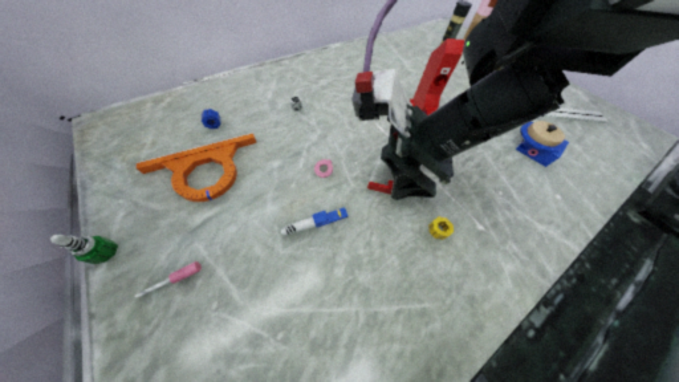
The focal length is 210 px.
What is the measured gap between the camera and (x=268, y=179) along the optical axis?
356mm

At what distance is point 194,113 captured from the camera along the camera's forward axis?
16.95 inches

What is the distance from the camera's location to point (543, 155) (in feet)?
1.312

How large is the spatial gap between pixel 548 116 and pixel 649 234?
289mm

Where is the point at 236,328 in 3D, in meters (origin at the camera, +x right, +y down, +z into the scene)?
(-0.123, 0.164, 0.245)

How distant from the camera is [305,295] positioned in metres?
0.268

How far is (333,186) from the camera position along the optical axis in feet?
1.170

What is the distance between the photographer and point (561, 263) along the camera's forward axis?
0.309m

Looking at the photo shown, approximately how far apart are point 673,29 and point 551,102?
0.179ft

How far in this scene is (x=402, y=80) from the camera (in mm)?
539

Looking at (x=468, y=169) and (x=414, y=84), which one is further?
(x=414, y=84)

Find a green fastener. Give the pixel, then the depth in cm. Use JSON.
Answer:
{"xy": [84, 248], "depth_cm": 25.0}

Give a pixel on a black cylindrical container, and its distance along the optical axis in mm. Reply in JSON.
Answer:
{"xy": [452, 28], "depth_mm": 600}

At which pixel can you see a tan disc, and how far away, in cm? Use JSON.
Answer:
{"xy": [545, 139], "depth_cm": 38.4}

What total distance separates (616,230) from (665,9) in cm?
42.0

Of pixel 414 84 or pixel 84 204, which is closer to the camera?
pixel 84 204

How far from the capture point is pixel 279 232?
1.012 feet

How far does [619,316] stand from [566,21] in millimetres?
392

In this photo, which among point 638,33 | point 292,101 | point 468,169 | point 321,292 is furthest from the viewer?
point 292,101

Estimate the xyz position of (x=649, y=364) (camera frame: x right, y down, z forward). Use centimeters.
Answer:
(37.1, 20.7, 24.7)
